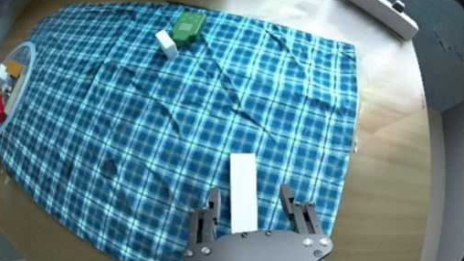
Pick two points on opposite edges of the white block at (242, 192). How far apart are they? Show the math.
Physical size ≈ 2.7 cm
Edges: (231, 193), (256, 192)
Size in pixels = √((256 − 231)² + (193 − 192)²) = 25 px
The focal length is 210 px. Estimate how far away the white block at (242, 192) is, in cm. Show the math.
Distance = focal length × physical size / size in pixels = 210 × 2.7 / 25 = 22.7 cm
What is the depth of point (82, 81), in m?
0.257
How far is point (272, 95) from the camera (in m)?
0.265
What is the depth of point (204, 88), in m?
0.262
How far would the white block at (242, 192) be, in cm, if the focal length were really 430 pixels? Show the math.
Distance = focal length × physical size / size in pixels = 430 × 2.7 / 25 = 46.4 cm
